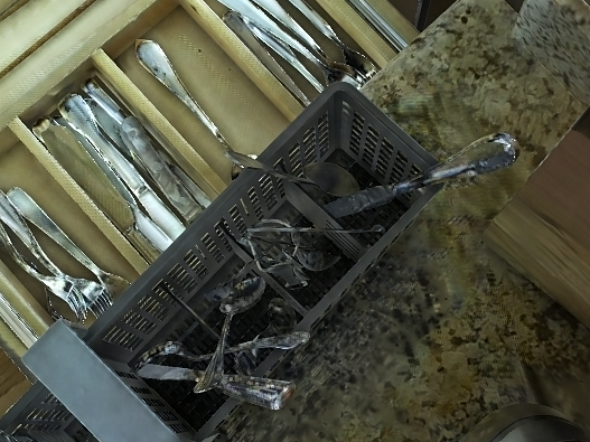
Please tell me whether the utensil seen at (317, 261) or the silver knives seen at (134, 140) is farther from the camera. the silver knives
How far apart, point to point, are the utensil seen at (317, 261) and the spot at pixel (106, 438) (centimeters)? 24.4 centimetres
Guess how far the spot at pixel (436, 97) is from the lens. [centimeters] 83.3 centimetres
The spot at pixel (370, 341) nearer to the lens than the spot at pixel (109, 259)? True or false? true
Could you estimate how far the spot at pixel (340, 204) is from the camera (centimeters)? 76.9 centimetres
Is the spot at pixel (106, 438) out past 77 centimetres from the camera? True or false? false
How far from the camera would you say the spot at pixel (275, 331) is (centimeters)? 75.4 centimetres
